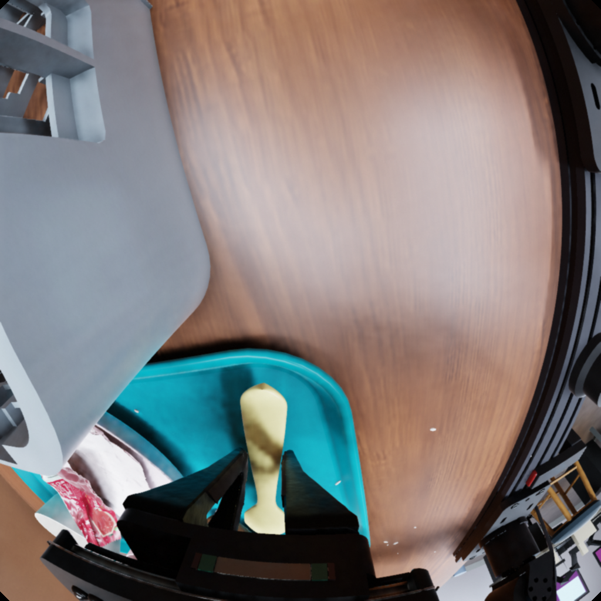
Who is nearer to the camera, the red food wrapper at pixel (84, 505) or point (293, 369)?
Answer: point (293, 369)
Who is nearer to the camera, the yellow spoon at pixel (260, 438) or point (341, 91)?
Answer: point (341, 91)
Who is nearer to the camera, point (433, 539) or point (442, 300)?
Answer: point (442, 300)
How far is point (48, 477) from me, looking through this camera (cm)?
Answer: 14.0 cm
